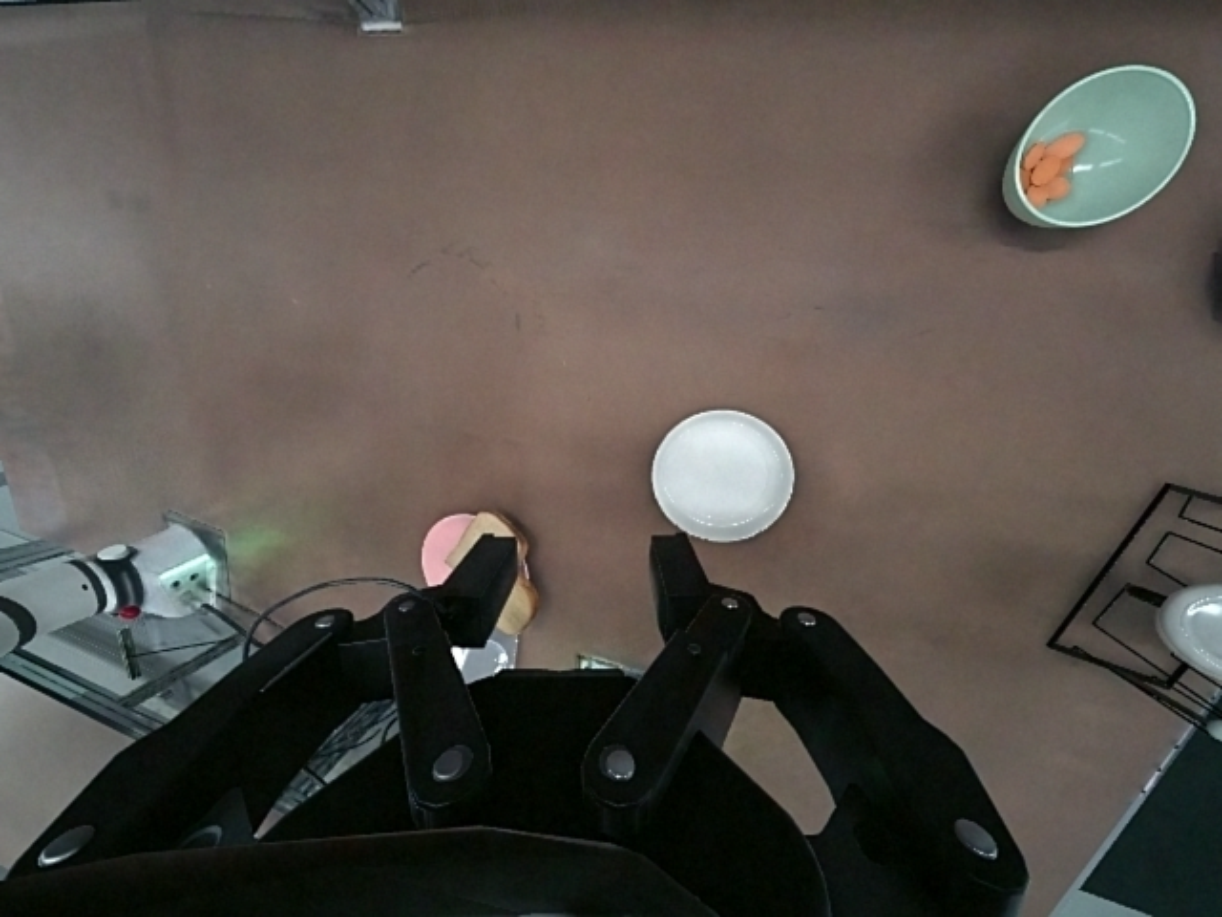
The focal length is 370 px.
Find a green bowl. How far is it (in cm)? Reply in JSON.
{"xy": [1148, 138], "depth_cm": 33.5}
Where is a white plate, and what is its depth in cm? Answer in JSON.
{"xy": [716, 478], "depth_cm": 52.5}
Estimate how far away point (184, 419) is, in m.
0.76
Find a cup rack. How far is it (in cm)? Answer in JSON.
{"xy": [1211, 732], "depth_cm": 32.2}
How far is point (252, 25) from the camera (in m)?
0.55
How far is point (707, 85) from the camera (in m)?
0.43
